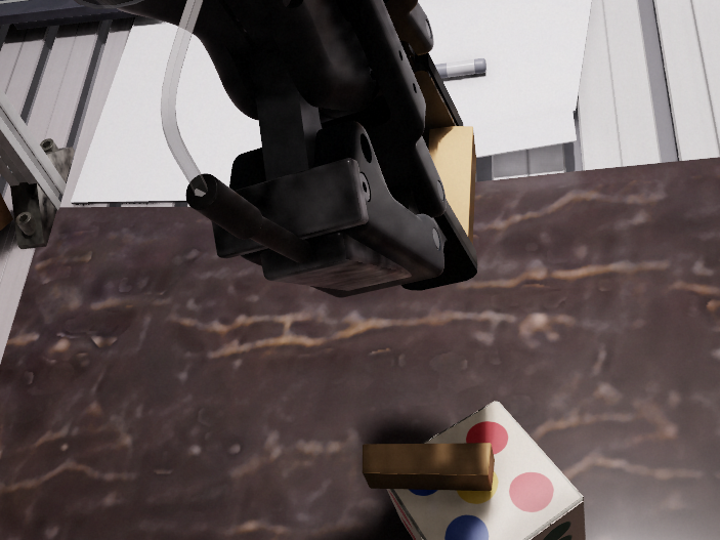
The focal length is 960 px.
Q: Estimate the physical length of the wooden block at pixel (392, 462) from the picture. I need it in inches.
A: 1.9
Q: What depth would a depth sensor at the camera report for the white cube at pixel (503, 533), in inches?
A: 13.6
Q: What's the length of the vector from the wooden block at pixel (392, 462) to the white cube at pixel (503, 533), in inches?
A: 1.8
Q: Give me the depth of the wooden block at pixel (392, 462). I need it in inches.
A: 14.0
